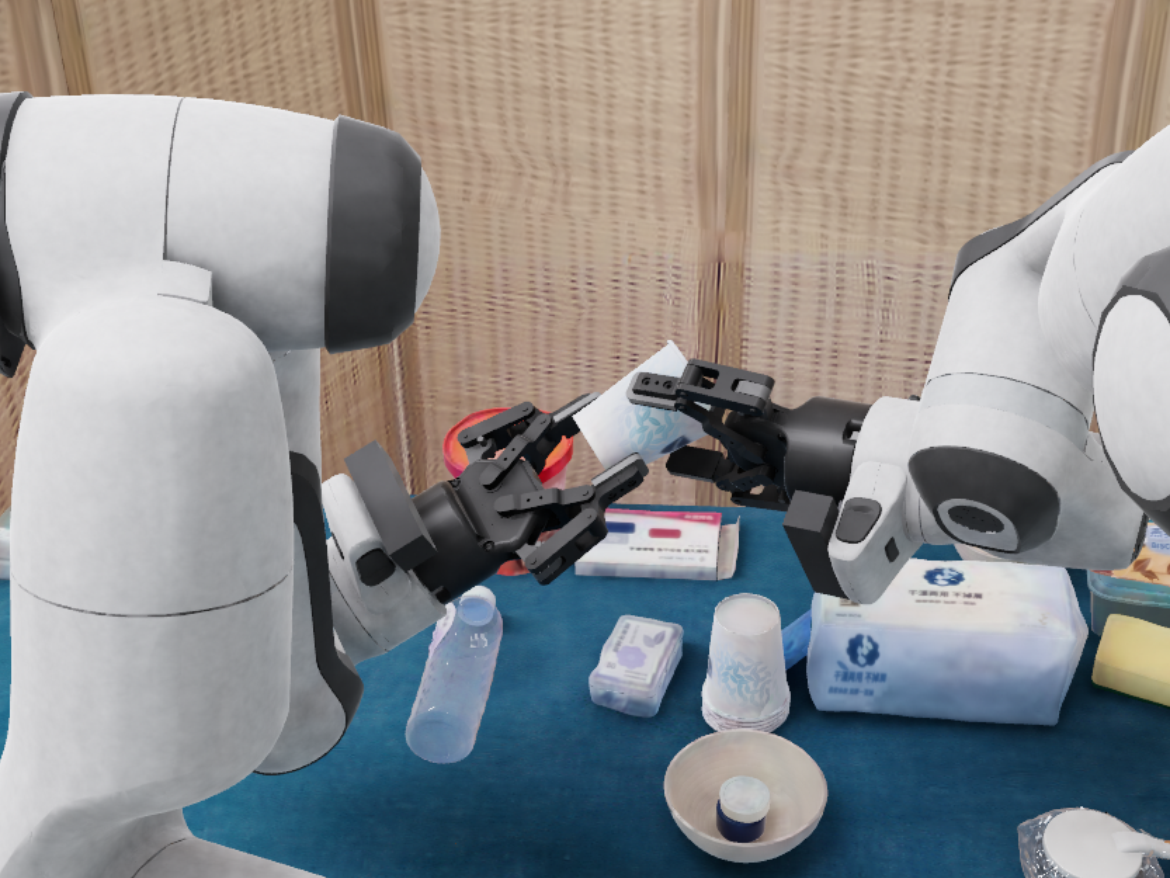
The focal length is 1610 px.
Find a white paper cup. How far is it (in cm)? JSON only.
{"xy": [733, 680], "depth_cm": 129.2}
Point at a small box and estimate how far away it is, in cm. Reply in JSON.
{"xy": [634, 642], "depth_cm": 136.8}
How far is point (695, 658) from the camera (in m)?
1.40
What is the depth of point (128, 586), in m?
0.60
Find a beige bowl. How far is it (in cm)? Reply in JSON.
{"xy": [783, 825], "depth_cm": 122.5}
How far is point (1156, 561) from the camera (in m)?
1.38
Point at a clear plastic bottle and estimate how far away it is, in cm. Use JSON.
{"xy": [451, 660], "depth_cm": 130.8}
